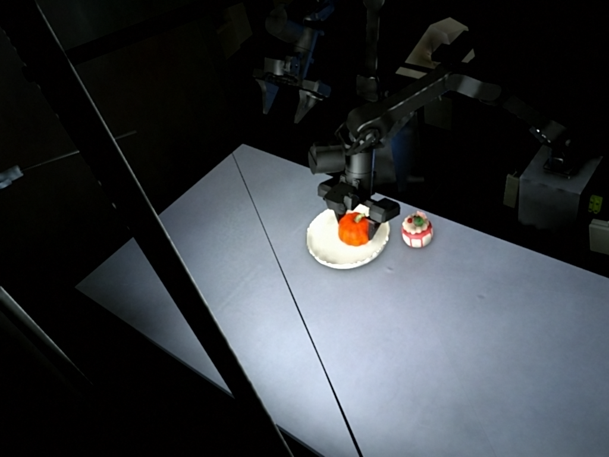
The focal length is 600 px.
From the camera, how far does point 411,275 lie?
4.240 feet

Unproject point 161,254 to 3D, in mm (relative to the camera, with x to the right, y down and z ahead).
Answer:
(-114, 21, 479)

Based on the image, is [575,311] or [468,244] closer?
[575,311]

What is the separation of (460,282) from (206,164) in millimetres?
1967

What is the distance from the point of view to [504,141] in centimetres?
261.9

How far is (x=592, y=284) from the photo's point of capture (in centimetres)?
117.9

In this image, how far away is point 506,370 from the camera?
109.7cm

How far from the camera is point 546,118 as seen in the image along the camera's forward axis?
1.27 metres

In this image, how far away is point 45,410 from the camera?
68.8 cm

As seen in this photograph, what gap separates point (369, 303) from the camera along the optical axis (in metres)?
1.27

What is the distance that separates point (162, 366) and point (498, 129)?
5.913 feet

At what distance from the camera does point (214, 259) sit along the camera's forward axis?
145.8 cm

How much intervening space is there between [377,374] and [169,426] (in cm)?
113.1

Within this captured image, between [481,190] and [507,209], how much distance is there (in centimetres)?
46.6

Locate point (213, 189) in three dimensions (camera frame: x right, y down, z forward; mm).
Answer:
(-249, -106, 1642)

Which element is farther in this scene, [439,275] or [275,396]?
[439,275]

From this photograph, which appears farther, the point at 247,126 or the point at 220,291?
the point at 247,126
